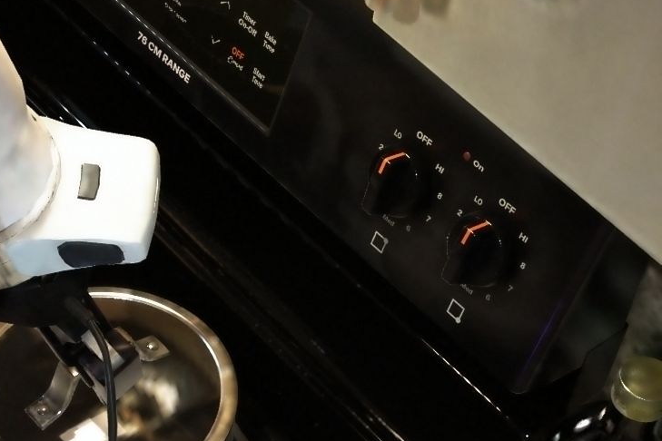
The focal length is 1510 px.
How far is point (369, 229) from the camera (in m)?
1.00
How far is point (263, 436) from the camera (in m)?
1.11
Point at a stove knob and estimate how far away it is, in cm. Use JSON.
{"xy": [396, 175], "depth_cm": 94.5}
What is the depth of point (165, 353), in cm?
96.9
